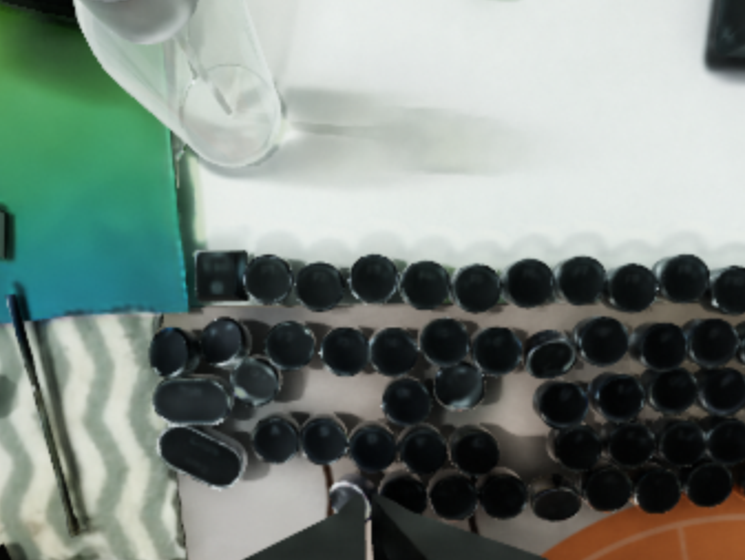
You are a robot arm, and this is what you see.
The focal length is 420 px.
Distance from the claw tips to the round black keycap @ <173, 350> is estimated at 81 millimeters.
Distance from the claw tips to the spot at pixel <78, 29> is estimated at 177 millimeters.
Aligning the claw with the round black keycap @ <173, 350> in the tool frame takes 62 millimeters left and 51 millimeters up.
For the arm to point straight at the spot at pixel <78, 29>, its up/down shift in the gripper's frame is 151 millimeters up.
